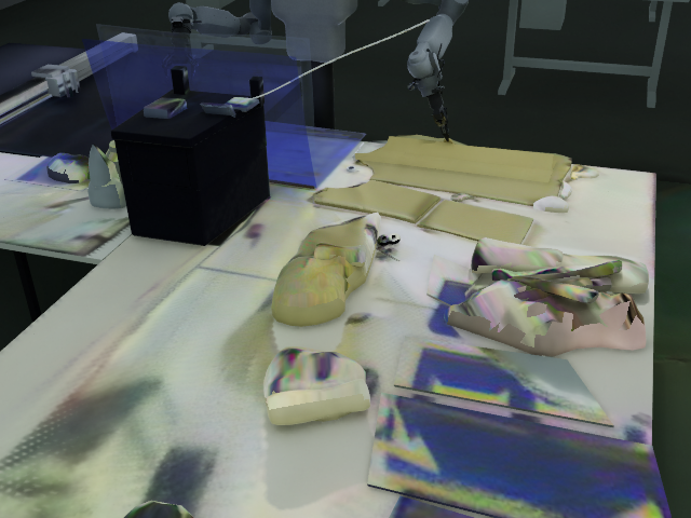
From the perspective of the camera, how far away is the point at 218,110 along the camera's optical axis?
2.353 meters

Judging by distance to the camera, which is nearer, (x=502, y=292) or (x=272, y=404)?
(x=272, y=404)

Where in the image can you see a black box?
(162,149)

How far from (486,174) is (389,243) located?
569 millimetres

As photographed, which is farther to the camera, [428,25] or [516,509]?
[428,25]

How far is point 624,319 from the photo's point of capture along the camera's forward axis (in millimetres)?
1931

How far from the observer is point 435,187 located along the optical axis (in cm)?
270.1

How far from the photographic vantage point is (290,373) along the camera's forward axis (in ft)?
5.925

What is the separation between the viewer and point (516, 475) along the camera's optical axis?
1.600 metres

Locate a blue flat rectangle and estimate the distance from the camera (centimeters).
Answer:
(444, 466), 162.3 centimeters

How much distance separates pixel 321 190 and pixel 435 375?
1001mm

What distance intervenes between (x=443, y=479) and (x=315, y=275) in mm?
709

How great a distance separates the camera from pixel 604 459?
1633mm

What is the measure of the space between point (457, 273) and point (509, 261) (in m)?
0.147

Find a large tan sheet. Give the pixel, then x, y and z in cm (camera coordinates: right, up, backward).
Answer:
(502, 159), at (55.5, 35.3, -285.4)

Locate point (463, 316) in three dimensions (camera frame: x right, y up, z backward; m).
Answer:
(0.295, -0.144, -2.017)

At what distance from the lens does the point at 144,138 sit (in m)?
2.258

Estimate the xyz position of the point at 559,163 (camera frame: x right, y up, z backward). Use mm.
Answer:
(753, 336, -2841)

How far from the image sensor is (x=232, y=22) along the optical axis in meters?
3.277

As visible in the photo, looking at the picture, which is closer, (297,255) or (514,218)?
(297,255)
